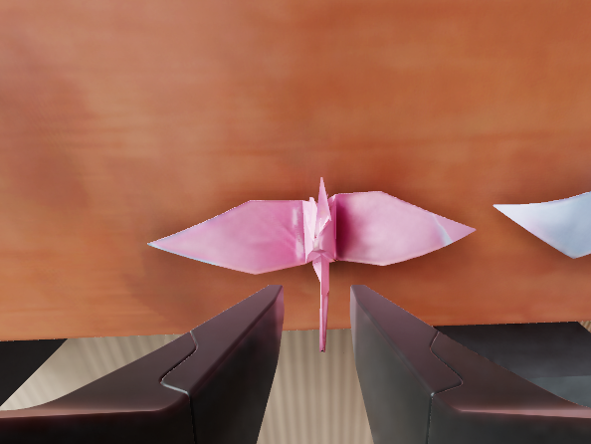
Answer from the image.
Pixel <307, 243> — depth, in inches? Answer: 5 inches.
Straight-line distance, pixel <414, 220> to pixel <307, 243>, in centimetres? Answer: 4 centimetres.
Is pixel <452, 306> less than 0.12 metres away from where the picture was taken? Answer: No.
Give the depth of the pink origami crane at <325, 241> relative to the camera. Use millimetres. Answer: 115 millimetres.
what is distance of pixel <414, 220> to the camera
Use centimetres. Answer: 11 centimetres.
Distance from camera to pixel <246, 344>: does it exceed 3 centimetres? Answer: Yes.
